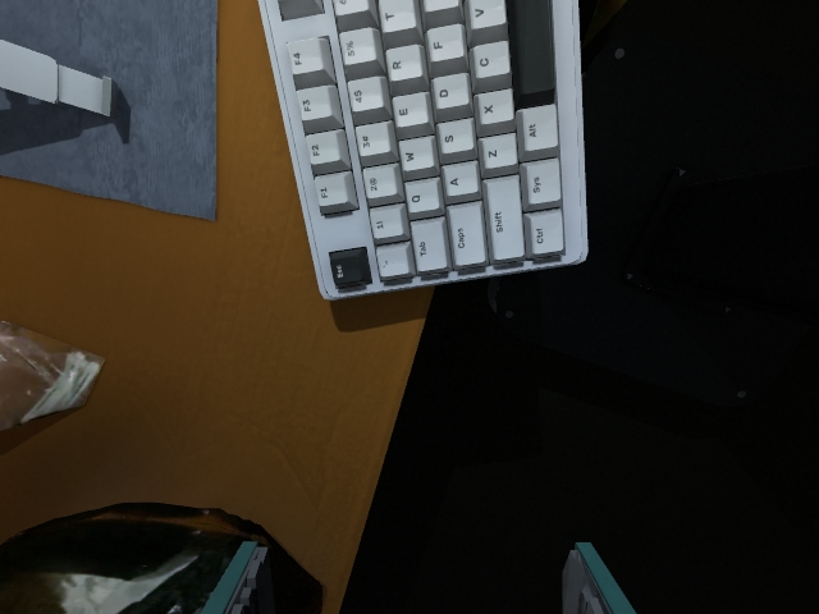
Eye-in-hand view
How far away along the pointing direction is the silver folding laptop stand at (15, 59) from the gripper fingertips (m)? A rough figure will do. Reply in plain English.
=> In the gripper's forward direction, the gap from the tips to the silver folding laptop stand at (15, 59) measures 0.12 m.
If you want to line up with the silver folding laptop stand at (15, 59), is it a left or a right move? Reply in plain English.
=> Relative to the gripper, the silver folding laptop stand at (15, 59) is on the left.
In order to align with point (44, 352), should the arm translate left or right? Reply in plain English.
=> Horizontally, point (44, 352) is offset from the gripper to the left.
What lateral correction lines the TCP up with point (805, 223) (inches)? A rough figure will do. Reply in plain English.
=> For the fingers to line up with point (805, 223), the hand should shift 14 in right.
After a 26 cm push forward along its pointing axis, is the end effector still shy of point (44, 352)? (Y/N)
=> N
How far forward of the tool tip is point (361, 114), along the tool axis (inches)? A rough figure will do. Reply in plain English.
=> For the fingertips to be even with point (361, 114), the arm must advance 4 in.
